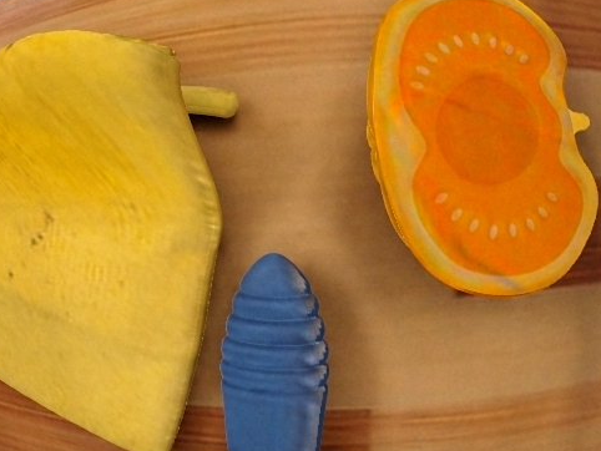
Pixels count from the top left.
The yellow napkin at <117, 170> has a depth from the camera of 8.8 centimeters.
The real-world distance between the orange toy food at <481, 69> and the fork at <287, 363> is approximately 7.1 centimeters.
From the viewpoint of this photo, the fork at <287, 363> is 8.6 centimeters away.
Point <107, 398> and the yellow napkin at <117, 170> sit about 6.4 centimeters from each other.
